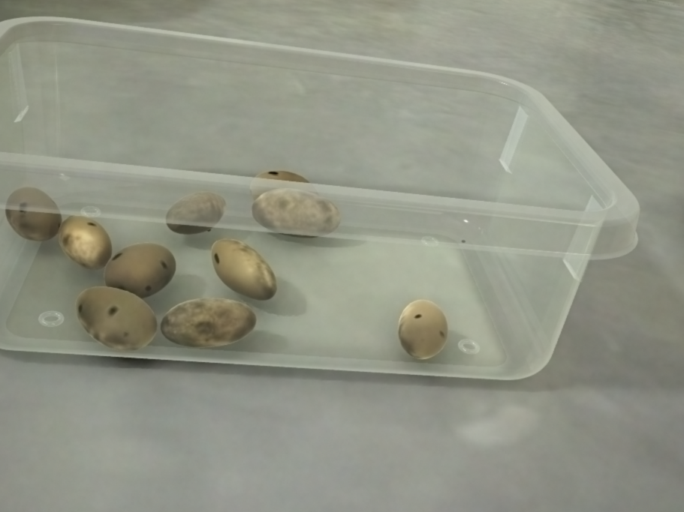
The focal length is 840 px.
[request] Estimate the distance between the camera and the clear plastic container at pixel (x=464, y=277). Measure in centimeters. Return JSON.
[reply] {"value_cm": 18.1}
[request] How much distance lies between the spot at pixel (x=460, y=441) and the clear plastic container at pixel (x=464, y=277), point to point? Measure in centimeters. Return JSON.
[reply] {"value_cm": 3.6}
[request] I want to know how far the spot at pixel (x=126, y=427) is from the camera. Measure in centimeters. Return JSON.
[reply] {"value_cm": 17.2}
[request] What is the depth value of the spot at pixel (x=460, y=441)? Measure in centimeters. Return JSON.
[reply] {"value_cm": 18.3}
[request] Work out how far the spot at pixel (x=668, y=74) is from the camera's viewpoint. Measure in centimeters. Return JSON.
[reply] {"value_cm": 50.1}
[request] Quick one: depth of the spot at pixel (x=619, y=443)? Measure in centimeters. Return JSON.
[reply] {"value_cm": 19.0}
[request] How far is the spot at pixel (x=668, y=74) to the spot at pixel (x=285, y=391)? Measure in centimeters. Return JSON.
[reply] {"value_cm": 40.0}
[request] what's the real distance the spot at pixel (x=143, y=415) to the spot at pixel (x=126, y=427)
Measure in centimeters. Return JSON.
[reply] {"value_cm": 0.5}
